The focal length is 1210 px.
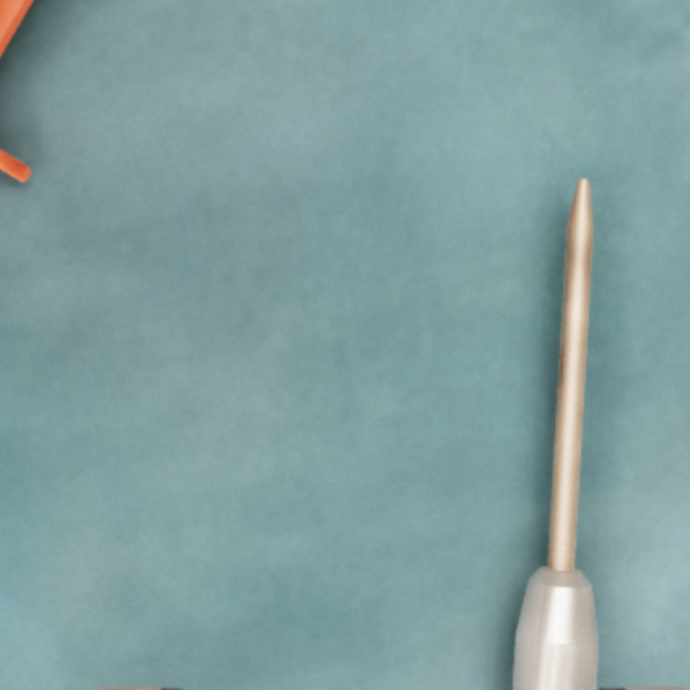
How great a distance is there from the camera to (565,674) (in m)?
0.173

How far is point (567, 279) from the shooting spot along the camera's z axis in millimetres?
180

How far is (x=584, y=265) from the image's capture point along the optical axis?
0.588 ft

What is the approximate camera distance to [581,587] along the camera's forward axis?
0.575 ft

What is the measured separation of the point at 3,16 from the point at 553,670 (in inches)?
5.03

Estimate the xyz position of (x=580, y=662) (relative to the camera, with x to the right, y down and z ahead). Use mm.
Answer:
(34, 46, 173)

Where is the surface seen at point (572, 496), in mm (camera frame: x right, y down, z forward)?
(34, 22, 178)

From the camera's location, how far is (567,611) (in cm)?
17.4

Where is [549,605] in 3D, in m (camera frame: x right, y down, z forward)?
(0.030, 0.038, 0.174)

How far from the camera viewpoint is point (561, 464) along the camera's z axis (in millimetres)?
178

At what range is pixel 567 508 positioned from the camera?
17.8 cm

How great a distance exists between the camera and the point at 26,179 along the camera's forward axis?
18.8 centimetres

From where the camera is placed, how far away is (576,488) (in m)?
0.178
